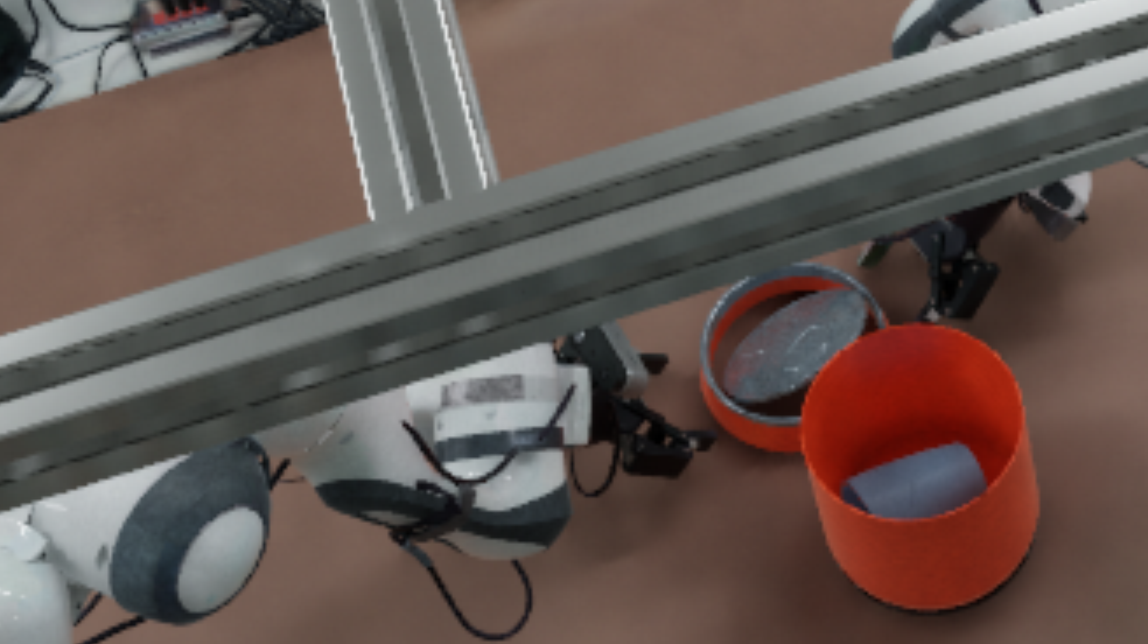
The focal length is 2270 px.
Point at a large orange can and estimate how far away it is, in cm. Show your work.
Position in the image: (957, 554)
Opposite edges: (892, 325), (949, 611)
Size in the image = √((949 - 892)² + (611 - 325)²) = 292 px
Physical size ≈ 23.9 cm
Depth = focal length × physical size / size in the image = 2270 × 23.9 / 292 = 185.8 cm
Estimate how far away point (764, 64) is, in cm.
224.4
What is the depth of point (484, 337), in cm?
72.6
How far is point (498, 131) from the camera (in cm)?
223.5
